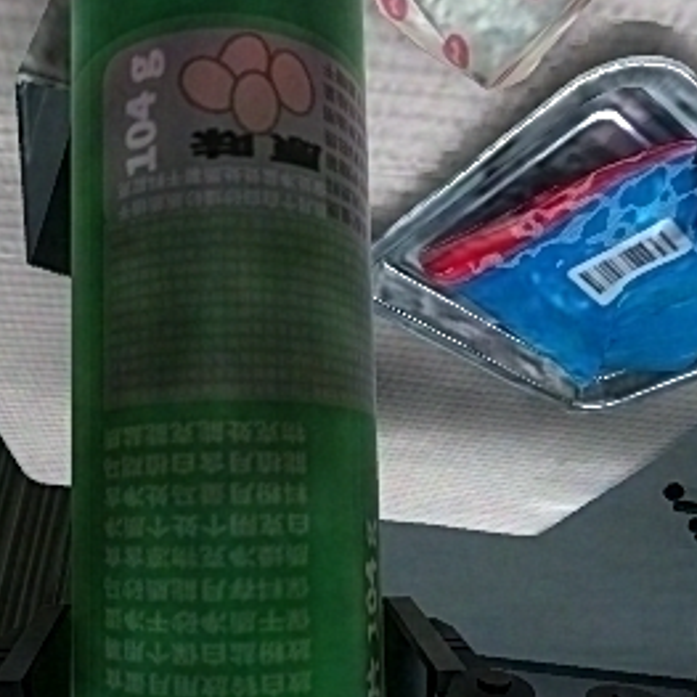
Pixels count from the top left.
Measured from the camera, the blue snack bag at [677, 274] is 39.7cm away.
The scene depth at the green chip can at [181, 321] is 11.5cm.
The spot at [170, 565] has a depth from the camera of 10.4cm.
Checking the spot at [22, 152] against the spot at [258, 481], the farther from the camera turns out to be the spot at [22, 152].
The z-distance from the camera to the spot at [194, 226] is 11.9cm.
Along the camera's viewing axis, the spot at [128, 382] is 11.4cm out.
The segment joining the green chip can at [181, 321] and the spot at [258, 481] has a length of 3.0cm.
Between the spot at [213, 70] and the spot at [215, 557], the one that comes first in depth is the spot at [215, 557].
